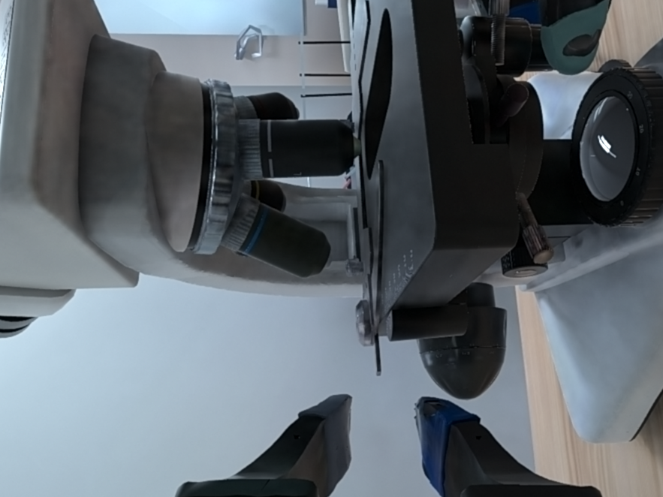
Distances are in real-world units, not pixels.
Going straight from the point at (297,128) to the point at (381,345) covers 122 centimeters.
From the lens, the point at (109,335) is about 142 centimeters away.
Seen from the camera, the point at (203,187) lies at a depth of 20 centimeters.
From the camera, the point at (371,275) is more distant than the point at (460,263) by 9 centimeters.
The point at (381,345) is at a depth of 138 centimeters.
